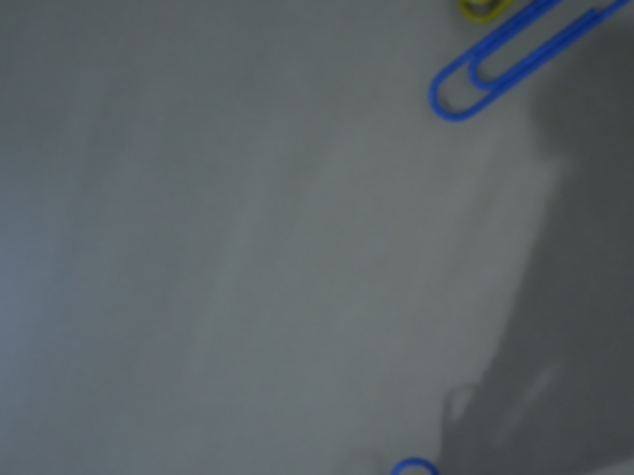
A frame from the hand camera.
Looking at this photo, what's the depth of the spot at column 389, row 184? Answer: ~0.174 m.
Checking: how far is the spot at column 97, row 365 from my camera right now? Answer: ~0.196 m.
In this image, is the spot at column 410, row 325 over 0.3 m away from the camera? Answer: No.
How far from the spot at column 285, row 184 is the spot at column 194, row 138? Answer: ~0.021 m.
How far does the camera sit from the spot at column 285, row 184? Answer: ~0.176 m.
